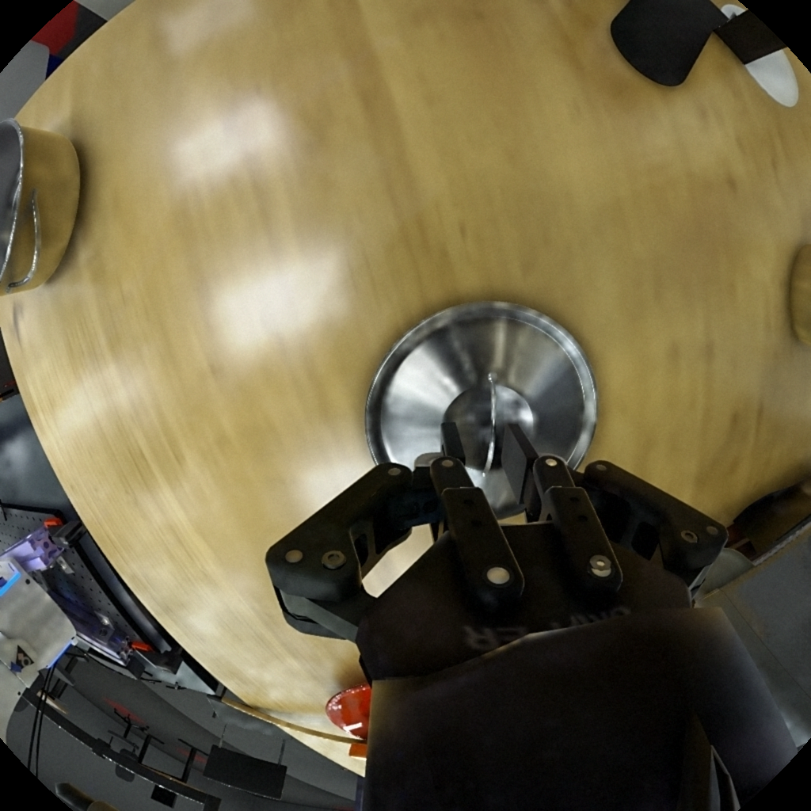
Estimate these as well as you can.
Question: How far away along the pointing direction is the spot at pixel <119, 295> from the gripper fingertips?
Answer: 0.013 m

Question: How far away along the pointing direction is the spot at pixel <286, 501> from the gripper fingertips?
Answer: 0.013 m

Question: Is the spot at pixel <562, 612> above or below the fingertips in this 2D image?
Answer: Below

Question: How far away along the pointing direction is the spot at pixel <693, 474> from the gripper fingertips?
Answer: 0.013 m

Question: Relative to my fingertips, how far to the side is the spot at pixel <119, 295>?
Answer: Left: 0.205 m

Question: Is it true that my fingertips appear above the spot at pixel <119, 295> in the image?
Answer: No

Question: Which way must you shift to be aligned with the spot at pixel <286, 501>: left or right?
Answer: Left

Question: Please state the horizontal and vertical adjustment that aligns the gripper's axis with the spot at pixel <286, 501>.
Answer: Left: 0.107 m, then down: 0.050 m

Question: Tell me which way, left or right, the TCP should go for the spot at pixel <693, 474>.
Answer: Right

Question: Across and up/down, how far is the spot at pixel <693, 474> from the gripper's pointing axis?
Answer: Right: 0.161 m, then down: 0.036 m

